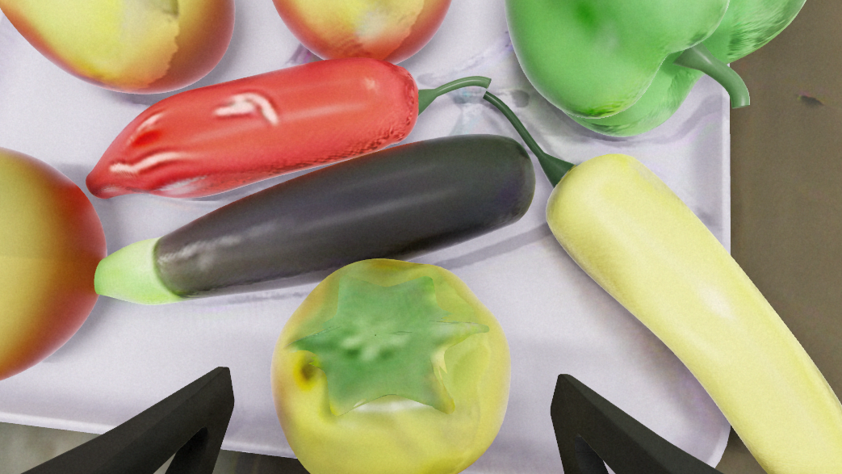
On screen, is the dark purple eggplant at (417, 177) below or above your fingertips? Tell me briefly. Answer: The dark purple eggplant at (417, 177) appears above the fingertips in the image.
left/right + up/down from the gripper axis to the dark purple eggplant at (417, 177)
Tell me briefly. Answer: 1 cm right and 5 cm up in the gripper's frame.
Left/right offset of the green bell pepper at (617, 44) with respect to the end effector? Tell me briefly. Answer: Roughly 7 cm right.
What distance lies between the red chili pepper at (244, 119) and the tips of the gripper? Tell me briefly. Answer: Around 10 cm to the red chili pepper at (244, 119).
